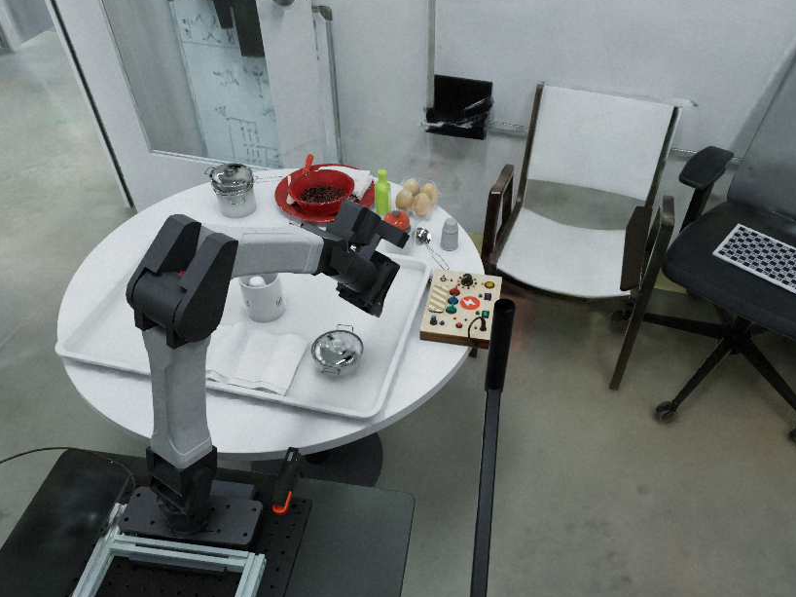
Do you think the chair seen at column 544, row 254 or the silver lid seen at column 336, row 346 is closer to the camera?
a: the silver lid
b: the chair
a
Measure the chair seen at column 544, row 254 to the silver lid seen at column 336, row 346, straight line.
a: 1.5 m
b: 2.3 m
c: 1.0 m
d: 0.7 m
c
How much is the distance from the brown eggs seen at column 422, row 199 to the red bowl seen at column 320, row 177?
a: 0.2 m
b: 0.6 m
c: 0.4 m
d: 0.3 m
d
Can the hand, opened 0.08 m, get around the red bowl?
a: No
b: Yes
a
